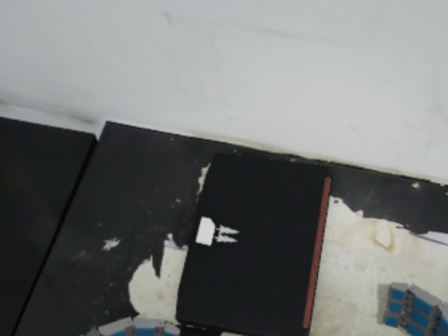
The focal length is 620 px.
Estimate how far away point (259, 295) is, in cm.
121.9
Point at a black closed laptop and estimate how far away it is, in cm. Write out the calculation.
Location: (241, 201)
Endpoints: (190, 237), (320, 256)
Apparent span = sqrt((320 - 190)**2 + (256 - 237)**2) = 131 px
Physical span ~ 26.6 cm
Distance = focal length * physical span / apparent span = 620 * 26.6 / 131 = 125.9 cm
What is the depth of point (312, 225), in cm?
126.7
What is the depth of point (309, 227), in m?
1.265
